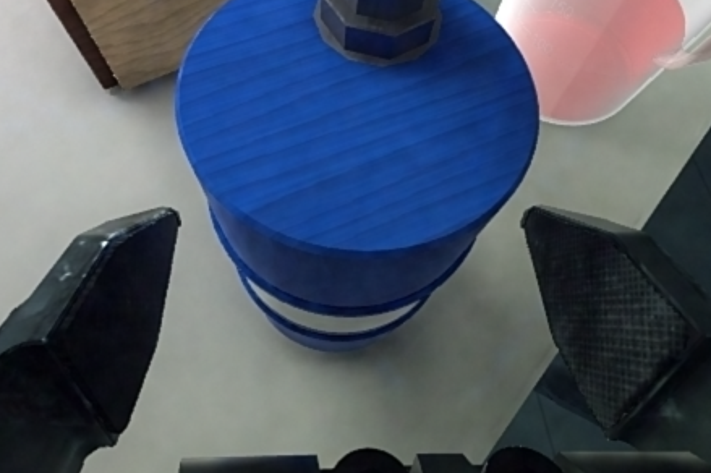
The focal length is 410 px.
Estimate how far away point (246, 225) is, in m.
0.06
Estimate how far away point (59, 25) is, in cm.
18.4
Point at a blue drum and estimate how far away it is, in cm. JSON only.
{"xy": [323, 151], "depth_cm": 6.3}
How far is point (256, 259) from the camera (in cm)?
7.5
